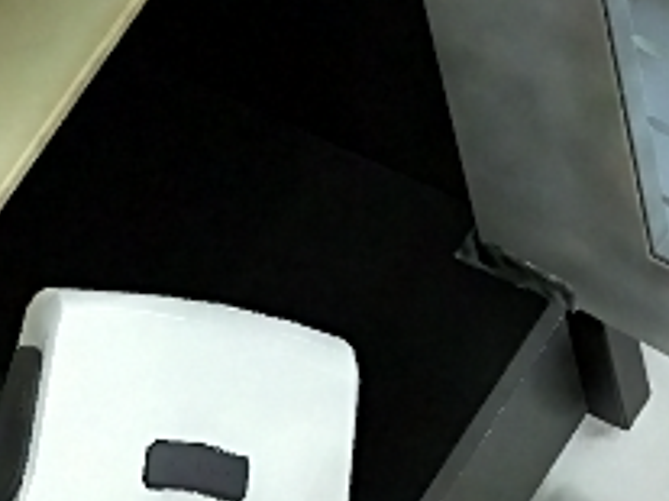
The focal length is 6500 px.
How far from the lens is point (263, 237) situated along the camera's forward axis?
148.0cm

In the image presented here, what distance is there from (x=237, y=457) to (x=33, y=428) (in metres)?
0.04

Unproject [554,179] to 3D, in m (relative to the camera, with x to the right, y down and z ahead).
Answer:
(0.048, -0.015, 1.406)

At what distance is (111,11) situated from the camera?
51.28 inches

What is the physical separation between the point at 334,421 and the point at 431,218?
9.39 inches

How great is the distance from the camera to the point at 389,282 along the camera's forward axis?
146.9 cm

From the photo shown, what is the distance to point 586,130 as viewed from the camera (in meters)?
1.38

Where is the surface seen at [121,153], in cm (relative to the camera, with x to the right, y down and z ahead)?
(-4.9, -2.2, 149.8)

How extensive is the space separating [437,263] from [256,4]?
0.07 meters

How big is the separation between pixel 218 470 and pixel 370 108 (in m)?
0.25

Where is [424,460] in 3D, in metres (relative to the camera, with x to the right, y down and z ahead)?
(0.020, 0.047, 1.443)

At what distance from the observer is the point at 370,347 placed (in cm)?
146.1

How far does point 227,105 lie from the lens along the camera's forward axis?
1501 mm

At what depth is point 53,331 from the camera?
4.021 feet

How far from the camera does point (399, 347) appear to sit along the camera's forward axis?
1460 millimetres

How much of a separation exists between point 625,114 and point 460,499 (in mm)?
155

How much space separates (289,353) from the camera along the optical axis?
1.24m
